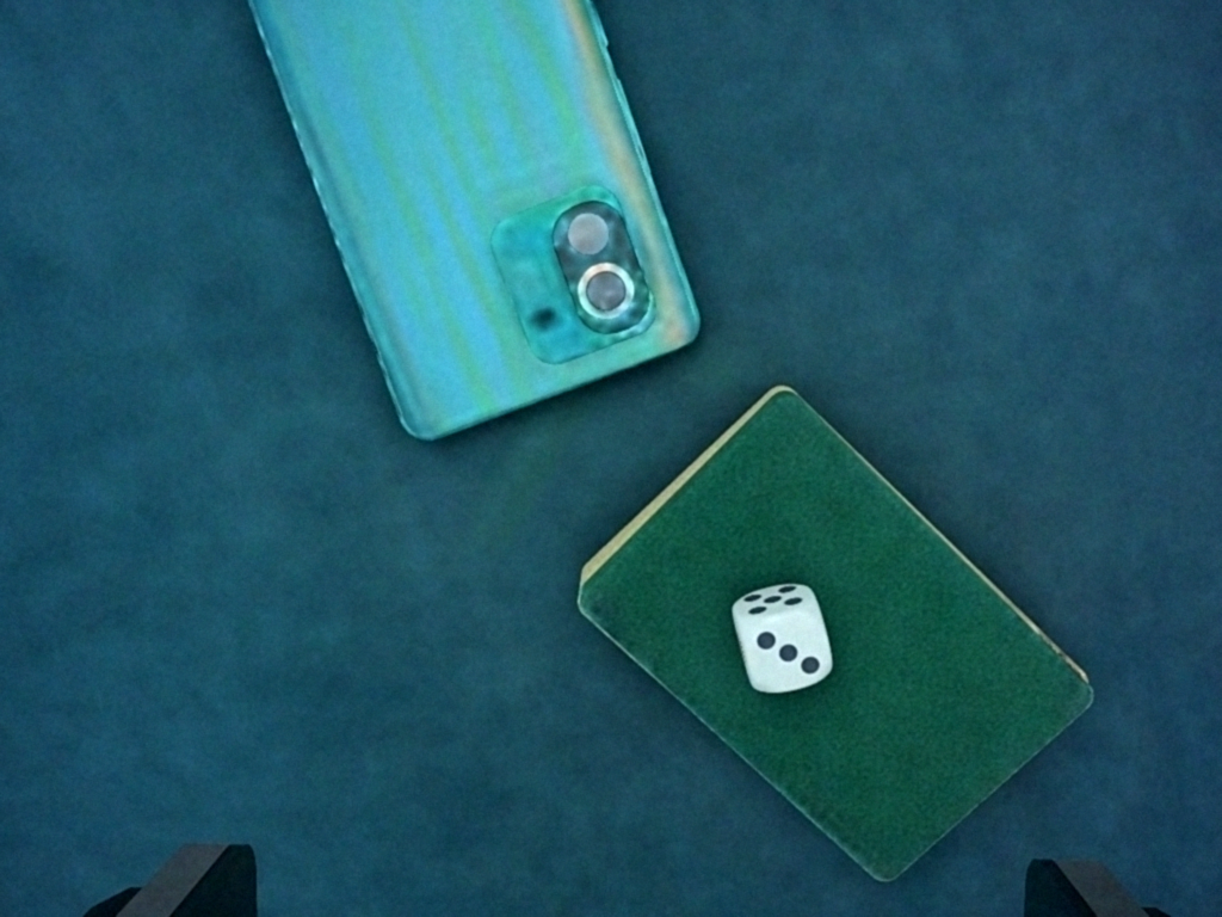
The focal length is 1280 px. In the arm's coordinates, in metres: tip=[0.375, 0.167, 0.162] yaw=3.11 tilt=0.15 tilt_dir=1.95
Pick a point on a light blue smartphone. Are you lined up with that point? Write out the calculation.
Light blue smartphone: pixel (475, 110)
Spot straight below the gripper: (603, 523)
Offset right in the image ≈ -0.028 m
Offset up in the image ≈ 0.094 m
Image right, in the arm's axes = (cos(yaw), sin(yaw)) = (cos(3.11), sin(3.11)) = (-1.000, 0.032)
Image up, in the arm's axes = (-sin(yaw), cos(yaw)) = (-0.032, -1.000)
Move = offset right × image right + offset up × image up = -0.028 × (-1.000, 0.032) + 0.094 × (-0.032, -1.000) = (0.025, -0.095) m
Target = tip + move = (0.375, 0.167) + (0.025, -0.095) = (0.400, 0.072) m
Length of the move = √(0.025² + (-0.095)²) = 0.098 m
Lined up (within 0.02 m)? 0.098 ≥ 0.02, so no
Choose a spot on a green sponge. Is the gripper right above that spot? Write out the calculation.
Green sponge: pixel (852, 742)
Spot straight below the gripper: (603, 523)
Offset right in the image ≈ 0.055 m
Offset up in the image ≈ -0.043 m
Image right, in the arm's axes = (cos(yaw), sin(yaw)) = (cos(3.11), sin(3.11)) = (-1.000, 0.032)
Image up, in the arm's axes = (-sin(yaw), cos(yaw)) = (-0.032, -1.000)
Move = offset right × image right + offset up × image up = 0.055 × (-1.000, 0.032) + (-0.043) × (-0.032, -1.000) = (-0.054, 0.045) m
Target = tip + move = (0.375, 0.167) + (-0.054, 0.045) = (0.321, 0.212) m
Length of the move = √((-0.054)² + 0.045²) = 0.070 m
Lined up (within 0.02 m)? 0.070 ≥ 0.02, so no
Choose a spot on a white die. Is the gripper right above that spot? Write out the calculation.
White die: pixel (795, 650)
Spot straight below the gripper: (603, 523)
Offset right in the image ≈ 0.038 m
Offset up in the image ≈ -0.015 m
Image right, in the arm's axes = (cos(yaw), sin(yaw)) = (cos(3.11), sin(3.11)) = (-1.000, 0.032)
Image up, in the arm's axes = (-sin(yaw), cos(yaw)) = (-0.032, -1.000)
Move = offset right × image right + offset up × image up = 0.038 × (-1.000, 0.032) + (-0.015) × (-0.032, -1.000) = (-0.038, 0.016) m
Target = tip + move = (0.375, 0.167) + (-0.038, 0.016) = (0.337, 0.183) m
Length of the move = √((-0.038)² + 0.016²) = 0.041 m
Lined up (within 0.02 m)? 0.041 ≥ 0.02, so no
